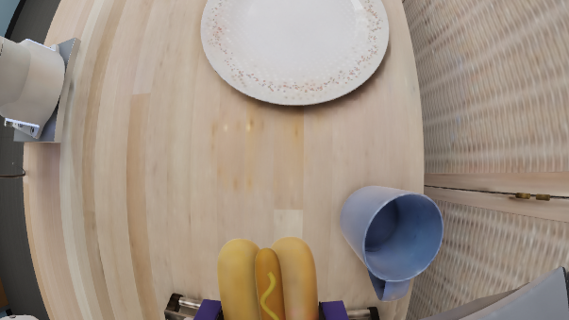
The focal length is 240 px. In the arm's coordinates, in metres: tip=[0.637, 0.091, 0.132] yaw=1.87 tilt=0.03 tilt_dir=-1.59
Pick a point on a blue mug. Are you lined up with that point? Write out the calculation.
Blue mug: at (377, 238)
Spot straight below the gripper: (281, 230)
Gap right in the picture ~ 0.121 m
Gap up in the picture ~ -0.014 m
Picture right, in the arm's axes = (cos(yaw), sin(yaw)) = (cos(1.87), sin(1.87)) = (-0.295, 0.956)
Picture up, in the arm's axes = (-sin(yaw), cos(yaw)) = (-0.956, -0.295)
Move = gap right * picture right + gap up * picture up = 0.121 * (-0.295, 0.956) + (-0.014) * (-0.956, -0.295) = (-0.022, 0.120) m
Target = tip + move = (0.637, 0.091) + (-0.022, 0.120) = (0.615, 0.211) m
Length of the move = sqrt((-0.022)**2 + 0.120**2) = 0.122 m
Lined up (within 0.02 m)? 0.122 >= 0.02, so no
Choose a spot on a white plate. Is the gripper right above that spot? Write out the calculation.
White plate: at (326, 46)
Spot straight below the gripper: (281, 230)
Gap right in the picture ~ 0.059 m
Gap up in the picture ~ 0.233 m
Picture right, in the arm's axes = (cos(yaw), sin(yaw)) = (cos(1.87), sin(1.87)) = (-0.295, 0.956)
Picture up, in the arm's axes = (-sin(yaw), cos(yaw)) = (-0.956, -0.295)
Move = gap right * picture right + gap up * picture up = 0.059 * (-0.295, 0.956) + 0.233 * (-0.956, -0.295) = (-0.240, -0.012) m
Target = tip + move = (0.637, 0.091) + (-0.240, -0.012) = (0.397, 0.079) m
Length of the move = sqrt((-0.240)**2 + (-0.012)**2) = 0.240 m
Lined up (within 0.02 m)? 0.240 >= 0.02, so no
